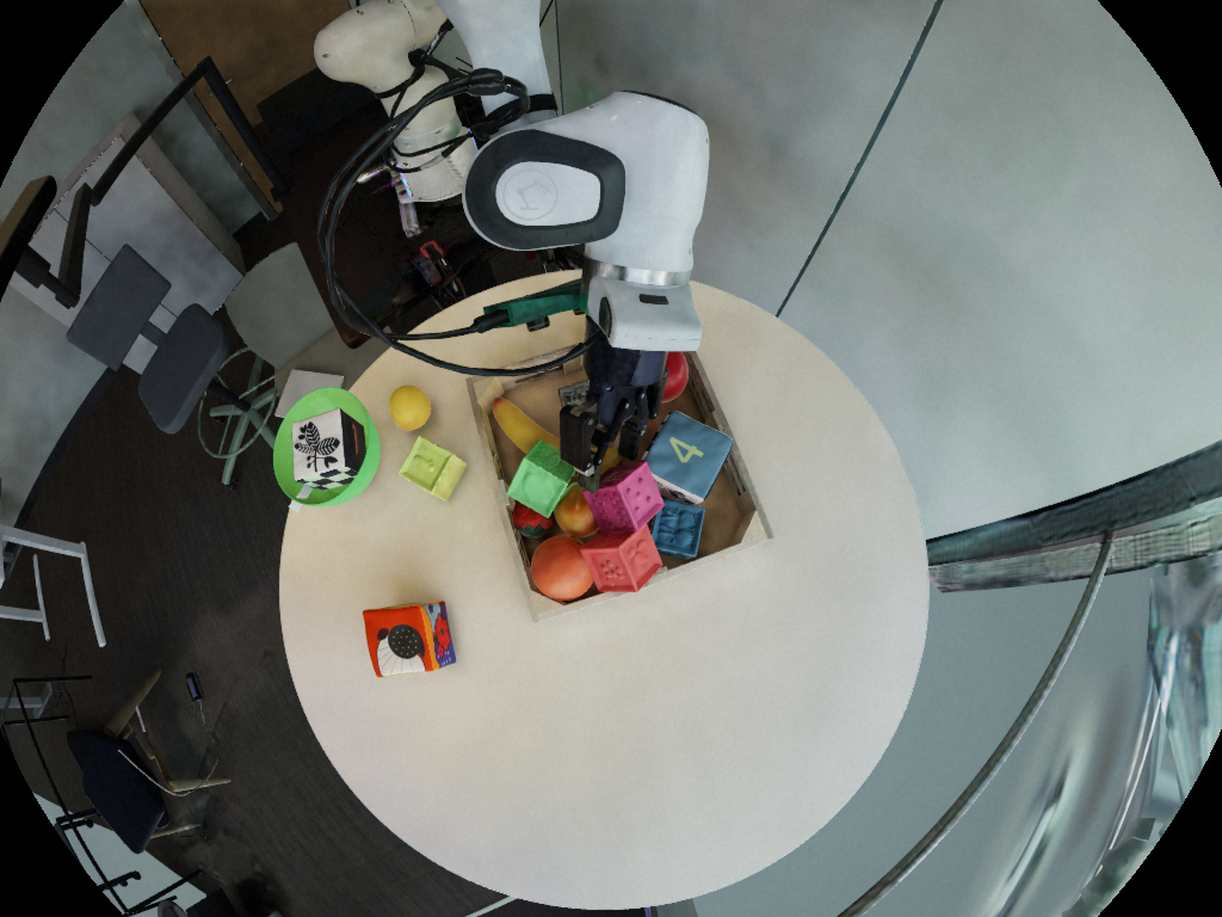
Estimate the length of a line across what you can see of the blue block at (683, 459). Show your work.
Physical size ≈ 8.2 cm
Endpoints: (649, 442), (718, 477)
Size in the image = sqrt((718 - 649)^2 + (477 - 442)^2) = 77 px
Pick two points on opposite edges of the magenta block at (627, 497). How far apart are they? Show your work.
Physical size ≈ 7.4 cm
Endpoints: (591, 512), (656, 485)
Size in the image = sqrt((656 - 591)^2 + (512 - 485)^2) = 70 px
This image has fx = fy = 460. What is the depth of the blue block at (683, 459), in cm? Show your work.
Distance = focal length * physical size / size in the image = 460 * 8.2 / 77 = 49.0 cm
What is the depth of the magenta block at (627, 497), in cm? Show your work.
Distance = focal length * physical size / size in the image = 460 * 7.4 / 70 = 48.6 cm
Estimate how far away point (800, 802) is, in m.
0.444
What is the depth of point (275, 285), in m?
1.088
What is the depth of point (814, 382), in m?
0.604
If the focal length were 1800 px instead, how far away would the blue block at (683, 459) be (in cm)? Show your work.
Distance = focal length * physical size / size in the image = 1800 * 8.2 / 77 = 191.7 cm
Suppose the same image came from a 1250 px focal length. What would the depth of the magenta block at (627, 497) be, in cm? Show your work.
Distance = focal length * physical size / size in the image = 1250 * 7.4 / 70 = 132.1 cm
